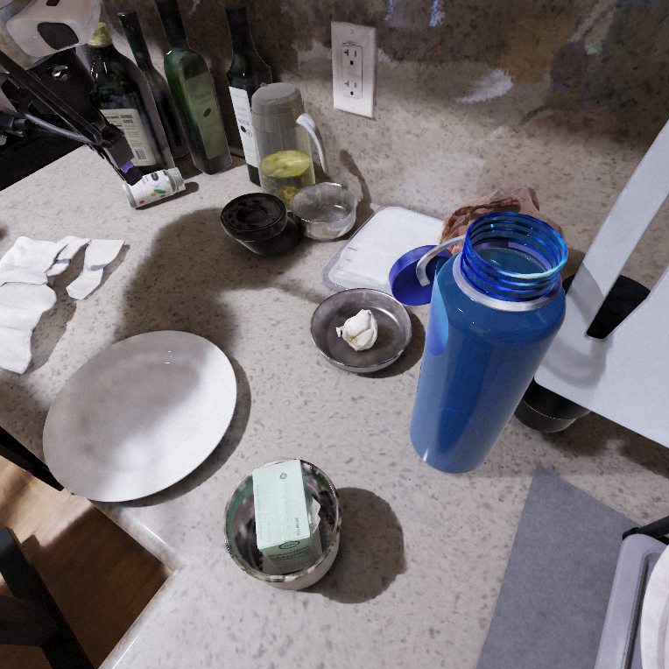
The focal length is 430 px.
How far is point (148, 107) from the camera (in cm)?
73.5
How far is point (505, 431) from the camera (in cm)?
48.7
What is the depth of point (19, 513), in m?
1.316
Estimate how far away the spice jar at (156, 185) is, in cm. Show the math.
Real size ≈ 8.8 cm
Opposite edges: (126, 196), (174, 179)
Size in the image = √((174 − 126)² + (196 − 179)²) = 51 px
Distance = focal length × real size / size in the image = 430 × 8.8 / 51 = 74.2 cm
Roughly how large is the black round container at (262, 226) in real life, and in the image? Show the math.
Real size ≈ 11.4 cm
Opposite edges: (241, 195), (276, 254)
Size in the image = √((276 − 241)² + (254 − 195)²) = 69 px
